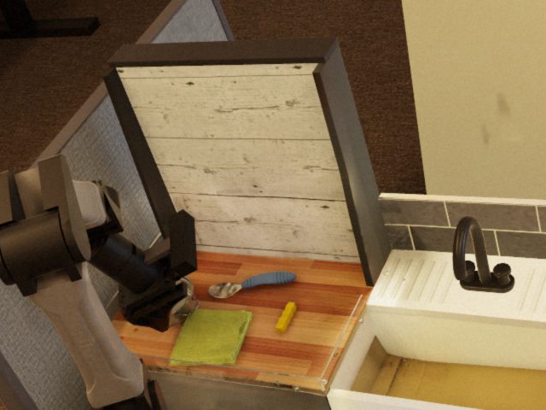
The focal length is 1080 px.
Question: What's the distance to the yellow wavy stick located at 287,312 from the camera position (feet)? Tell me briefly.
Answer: 5.0 ft or so.

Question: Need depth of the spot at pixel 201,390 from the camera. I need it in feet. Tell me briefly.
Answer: 5.1 ft.

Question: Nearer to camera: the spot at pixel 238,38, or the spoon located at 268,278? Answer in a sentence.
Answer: That would be the spoon located at 268,278.

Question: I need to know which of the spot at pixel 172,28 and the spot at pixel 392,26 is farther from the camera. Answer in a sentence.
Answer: That would be the spot at pixel 392,26.

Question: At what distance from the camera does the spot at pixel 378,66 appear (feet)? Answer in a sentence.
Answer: It's roughly 10.0 ft from the lens.

